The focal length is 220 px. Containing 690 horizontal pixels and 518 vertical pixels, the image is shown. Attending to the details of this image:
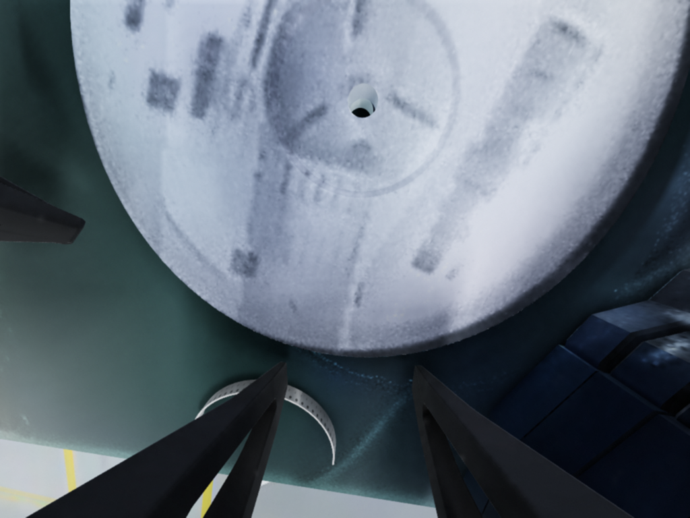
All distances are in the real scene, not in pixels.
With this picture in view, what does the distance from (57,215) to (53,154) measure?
5.9 cm

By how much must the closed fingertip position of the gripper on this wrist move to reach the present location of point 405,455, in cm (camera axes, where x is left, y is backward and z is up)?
(-3.4, -2.5, -6.0)

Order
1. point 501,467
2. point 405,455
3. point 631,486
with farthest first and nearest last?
point 405,455 → point 631,486 → point 501,467

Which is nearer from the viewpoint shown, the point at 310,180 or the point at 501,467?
the point at 501,467

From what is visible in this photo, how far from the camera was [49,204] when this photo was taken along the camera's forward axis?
0.066 meters

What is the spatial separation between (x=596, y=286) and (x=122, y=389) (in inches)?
9.88

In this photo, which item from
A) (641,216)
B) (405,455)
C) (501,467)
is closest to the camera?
(501,467)

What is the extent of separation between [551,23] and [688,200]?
0.097m

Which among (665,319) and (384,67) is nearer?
(384,67)

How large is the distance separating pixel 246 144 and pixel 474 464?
107 millimetres

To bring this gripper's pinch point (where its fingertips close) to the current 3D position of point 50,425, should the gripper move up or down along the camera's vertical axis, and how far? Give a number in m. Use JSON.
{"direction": "down", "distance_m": 0.050}

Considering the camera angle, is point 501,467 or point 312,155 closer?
point 501,467

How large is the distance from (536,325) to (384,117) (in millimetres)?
115

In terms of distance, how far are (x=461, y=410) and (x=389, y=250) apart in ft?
0.170

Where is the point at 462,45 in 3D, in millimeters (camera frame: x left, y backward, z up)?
(-32, -60, 59)

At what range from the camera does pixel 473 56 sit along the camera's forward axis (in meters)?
0.061

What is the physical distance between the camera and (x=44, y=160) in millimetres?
97

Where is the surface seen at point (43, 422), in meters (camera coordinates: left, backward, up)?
(0.187, -0.136, -0.101)

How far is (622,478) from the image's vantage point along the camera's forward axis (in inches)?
2.77

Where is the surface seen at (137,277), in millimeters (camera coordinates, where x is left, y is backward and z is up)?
(103, -109, -9)

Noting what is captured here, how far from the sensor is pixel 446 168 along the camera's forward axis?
0.223 feet

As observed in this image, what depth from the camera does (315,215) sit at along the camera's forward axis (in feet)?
0.241

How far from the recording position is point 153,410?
5.07 inches

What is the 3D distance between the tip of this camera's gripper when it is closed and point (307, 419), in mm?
49

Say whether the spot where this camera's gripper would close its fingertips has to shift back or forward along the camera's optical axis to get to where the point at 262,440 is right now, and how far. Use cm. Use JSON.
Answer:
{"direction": "back", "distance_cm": 2.1}

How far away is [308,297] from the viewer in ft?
0.265

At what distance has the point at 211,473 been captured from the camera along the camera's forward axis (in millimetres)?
52
